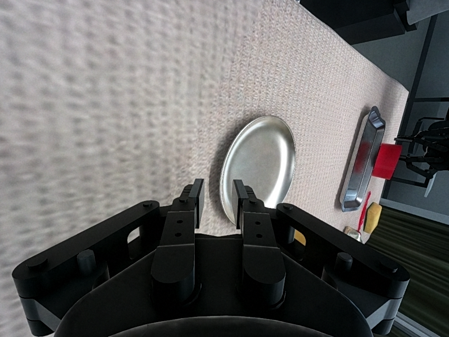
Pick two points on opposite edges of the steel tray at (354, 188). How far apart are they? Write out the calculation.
Physical size ≈ 25.7 cm
Edge pixels: (348, 211), (378, 110)
Size in the image = √((378 − 348)² + (211 − 110)²) = 105 px
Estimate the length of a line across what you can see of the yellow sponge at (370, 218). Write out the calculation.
Physical size ≈ 11.4 cm
Edge pixels: (367, 233), (375, 202)
Size in the image = √((375 − 367)² + (233 − 202)²) = 32 px
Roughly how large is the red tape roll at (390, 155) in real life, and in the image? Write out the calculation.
Physical size ≈ 9.8 cm
Edge pixels: (381, 178), (392, 144)
Size in the image = √((392 − 381)² + (178 − 144)²) = 36 px
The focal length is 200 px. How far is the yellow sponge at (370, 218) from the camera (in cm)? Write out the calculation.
Distance = focal length × physical size ÷ size in the image = 200 × 11.4 ÷ 32 = 71.2 cm
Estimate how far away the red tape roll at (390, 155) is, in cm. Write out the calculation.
Distance = focal length × physical size ÷ size in the image = 200 × 9.8 ÷ 36 = 54.4 cm
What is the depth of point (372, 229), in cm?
72.3
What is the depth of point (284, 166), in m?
0.283
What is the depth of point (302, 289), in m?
0.061
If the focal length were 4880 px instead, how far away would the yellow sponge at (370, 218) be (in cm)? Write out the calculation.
Distance = focal length × physical size ÷ size in the image = 4880 × 11.4 ÷ 32 = 1738.5 cm
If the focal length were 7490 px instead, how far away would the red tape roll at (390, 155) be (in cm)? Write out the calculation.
Distance = focal length × physical size ÷ size in the image = 7490 × 9.8 ÷ 36 = 2038.9 cm
